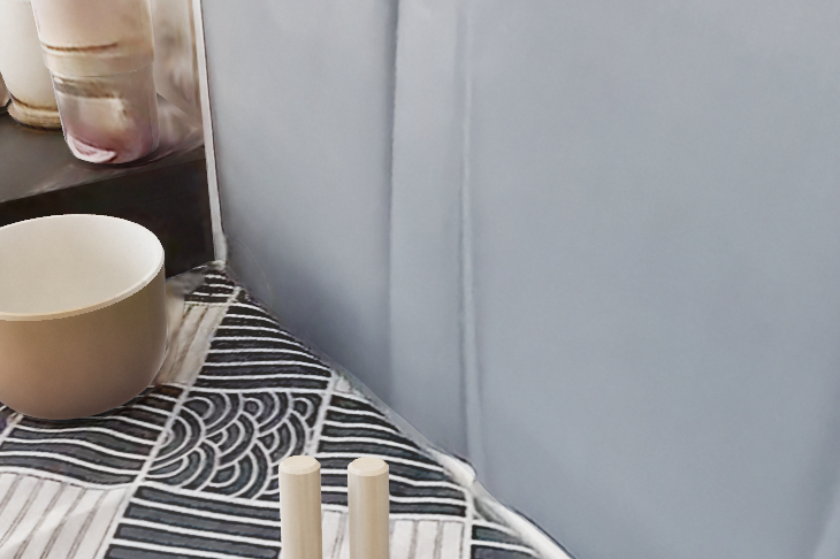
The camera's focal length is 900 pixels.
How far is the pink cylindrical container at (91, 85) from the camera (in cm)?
49.5
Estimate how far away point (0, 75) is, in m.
0.589
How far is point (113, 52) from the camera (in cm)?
49.6
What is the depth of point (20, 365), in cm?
41.0
